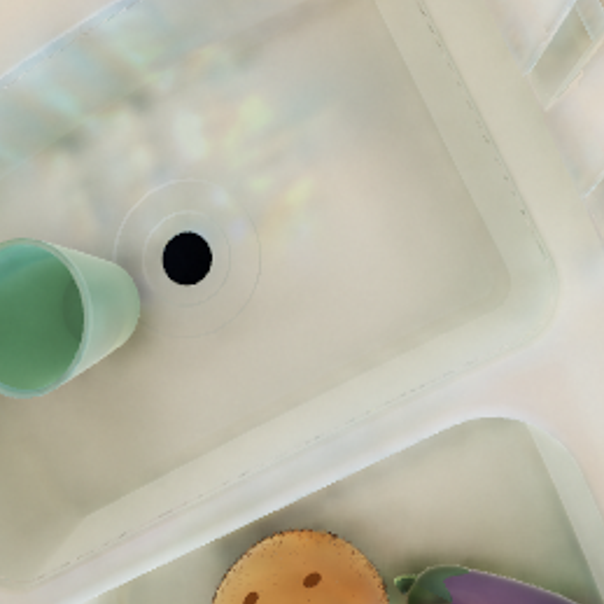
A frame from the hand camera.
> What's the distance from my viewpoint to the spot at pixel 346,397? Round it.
8 inches.
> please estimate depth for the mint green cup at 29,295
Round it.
9 inches.
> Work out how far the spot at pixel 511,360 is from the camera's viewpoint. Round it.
7 inches.
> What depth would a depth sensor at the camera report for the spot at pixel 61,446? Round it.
10 inches.
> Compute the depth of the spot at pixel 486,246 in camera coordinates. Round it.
9 inches.
